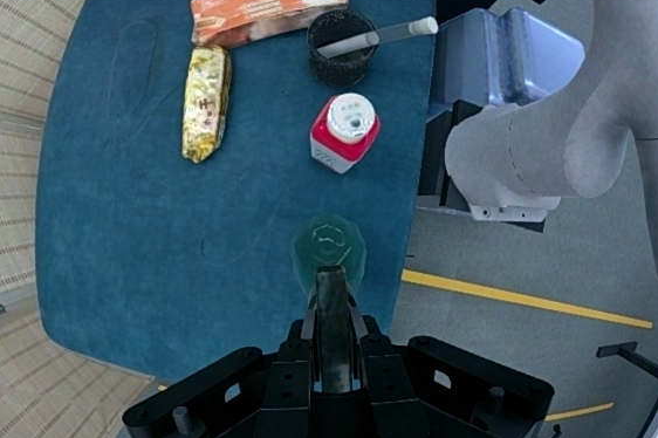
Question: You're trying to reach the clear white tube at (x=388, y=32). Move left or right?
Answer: right

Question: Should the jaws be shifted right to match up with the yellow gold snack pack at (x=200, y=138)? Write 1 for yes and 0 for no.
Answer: 0

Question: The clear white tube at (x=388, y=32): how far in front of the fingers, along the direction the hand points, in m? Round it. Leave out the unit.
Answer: 0.18

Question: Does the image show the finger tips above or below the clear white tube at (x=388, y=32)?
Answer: below

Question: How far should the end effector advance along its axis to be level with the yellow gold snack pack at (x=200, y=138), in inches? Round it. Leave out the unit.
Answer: 10

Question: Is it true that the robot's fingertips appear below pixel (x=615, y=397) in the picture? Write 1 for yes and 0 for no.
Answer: 0

